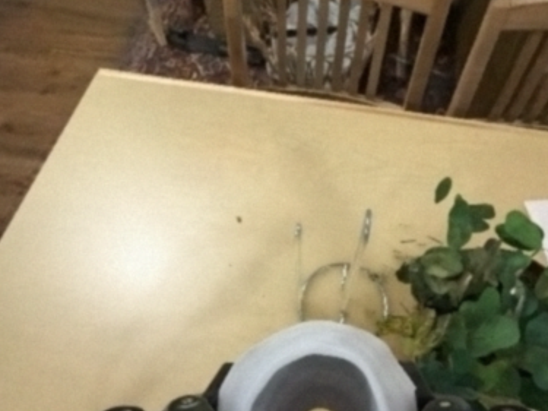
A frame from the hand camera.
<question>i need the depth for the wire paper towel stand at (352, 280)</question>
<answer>0.457 m</answer>
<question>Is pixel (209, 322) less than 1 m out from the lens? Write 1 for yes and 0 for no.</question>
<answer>1</answer>
